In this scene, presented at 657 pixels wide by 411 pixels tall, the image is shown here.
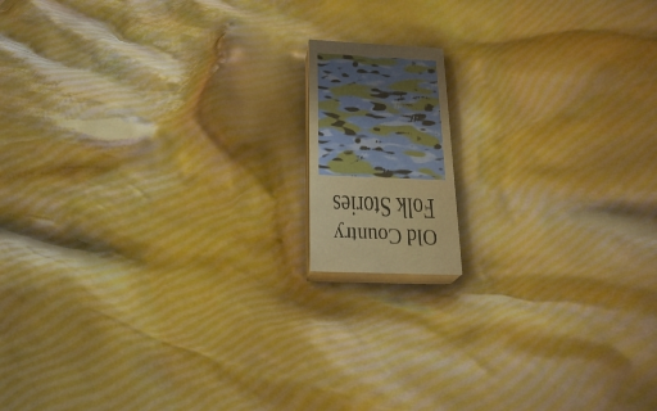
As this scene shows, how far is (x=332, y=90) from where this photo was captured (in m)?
0.564

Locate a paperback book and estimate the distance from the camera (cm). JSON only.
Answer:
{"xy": [363, 166], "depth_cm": 54.4}

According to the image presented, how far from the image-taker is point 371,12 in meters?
0.618

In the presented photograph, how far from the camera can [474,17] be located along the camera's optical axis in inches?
23.87

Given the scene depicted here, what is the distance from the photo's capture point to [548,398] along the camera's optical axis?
1.596 ft

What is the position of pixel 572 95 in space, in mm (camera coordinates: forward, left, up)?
(550, -194, 87)

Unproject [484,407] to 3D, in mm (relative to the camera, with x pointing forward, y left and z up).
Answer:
(488, -109, -142)

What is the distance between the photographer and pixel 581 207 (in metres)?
0.540

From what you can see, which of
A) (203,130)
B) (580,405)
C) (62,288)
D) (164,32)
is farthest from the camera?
(164,32)

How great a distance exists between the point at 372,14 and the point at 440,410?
0.342 metres

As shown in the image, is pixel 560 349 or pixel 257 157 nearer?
pixel 560 349

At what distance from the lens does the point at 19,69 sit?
1.847 ft

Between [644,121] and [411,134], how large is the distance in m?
0.178

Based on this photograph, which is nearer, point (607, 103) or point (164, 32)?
point (607, 103)

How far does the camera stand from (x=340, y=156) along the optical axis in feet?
1.785

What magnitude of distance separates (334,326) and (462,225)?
13.9cm

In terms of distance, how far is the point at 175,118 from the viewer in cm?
56.1

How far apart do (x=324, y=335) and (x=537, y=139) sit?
231 mm
